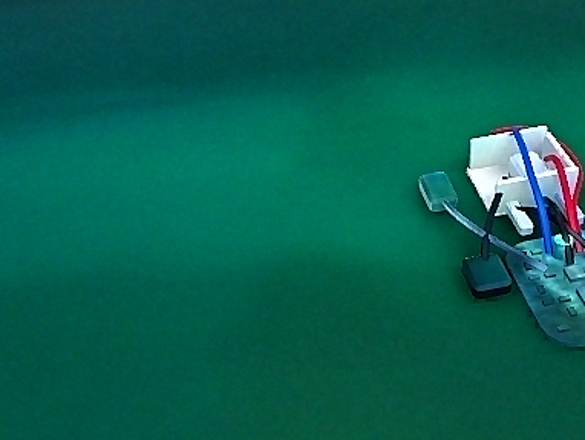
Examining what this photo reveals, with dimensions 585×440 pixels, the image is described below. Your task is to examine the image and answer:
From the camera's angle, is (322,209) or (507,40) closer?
(322,209)

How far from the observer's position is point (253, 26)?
37.2 centimetres

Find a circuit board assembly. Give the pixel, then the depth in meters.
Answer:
(530, 170), 0.237 meters

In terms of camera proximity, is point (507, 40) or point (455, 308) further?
point (507, 40)

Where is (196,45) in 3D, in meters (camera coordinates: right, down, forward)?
(-0.049, -0.089, 0.364)

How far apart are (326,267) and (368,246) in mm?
17

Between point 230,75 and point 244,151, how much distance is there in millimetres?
60

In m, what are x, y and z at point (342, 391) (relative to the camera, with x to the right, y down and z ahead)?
(0.014, 0.048, 0.206)

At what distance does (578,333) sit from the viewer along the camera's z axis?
209 millimetres

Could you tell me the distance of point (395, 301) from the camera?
22.8 centimetres

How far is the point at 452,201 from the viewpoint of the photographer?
0.821 feet

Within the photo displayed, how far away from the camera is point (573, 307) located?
0.21 metres

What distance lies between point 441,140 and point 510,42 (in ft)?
0.27

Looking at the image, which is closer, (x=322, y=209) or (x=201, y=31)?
(x=322, y=209)

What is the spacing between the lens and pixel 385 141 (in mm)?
288

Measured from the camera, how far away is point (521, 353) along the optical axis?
20.9cm

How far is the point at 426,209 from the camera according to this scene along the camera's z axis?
25.7 cm

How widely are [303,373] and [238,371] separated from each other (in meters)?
0.02
